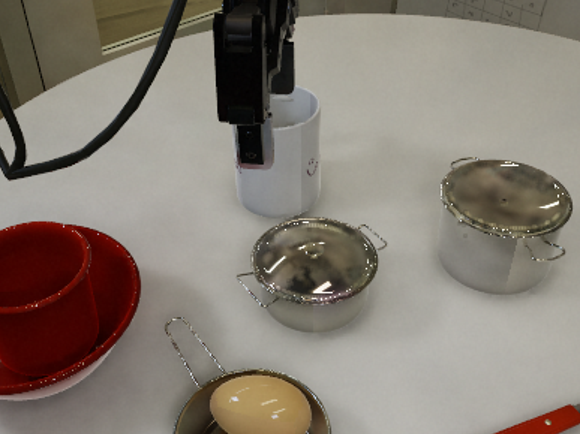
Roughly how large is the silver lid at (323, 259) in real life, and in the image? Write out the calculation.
Actual span ≈ 9.0 cm
Opposite edges: (255, 259), (372, 259)
Span in pixels = 372 - 255 = 117 px
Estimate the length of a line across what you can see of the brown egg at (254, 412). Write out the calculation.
Actual span ≈ 6.4 cm
Opposite edges: (211, 412), (311, 412)
Span in pixels = 311 - 211 = 100 px
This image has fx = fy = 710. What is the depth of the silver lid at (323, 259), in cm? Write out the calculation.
Depth = focal length · actual span / span in pixels = 710 · 9.0 / 117 = 54.6 cm
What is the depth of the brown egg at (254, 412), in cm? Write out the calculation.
Depth = focal length · actual span / span in pixels = 710 · 6.4 / 100 = 45.4 cm
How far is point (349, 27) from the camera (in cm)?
95.8
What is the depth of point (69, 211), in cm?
67.4
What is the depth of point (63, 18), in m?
1.710
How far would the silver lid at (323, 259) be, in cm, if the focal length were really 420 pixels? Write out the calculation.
Depth = focal length · actual span / span in pixels = 420 · 9.0 / 117 = 32.3 cm
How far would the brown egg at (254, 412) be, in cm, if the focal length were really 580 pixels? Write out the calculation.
Depth = focal length · actual span / span in pixels = 580 · 6.4 / 100 = 37.1 cm
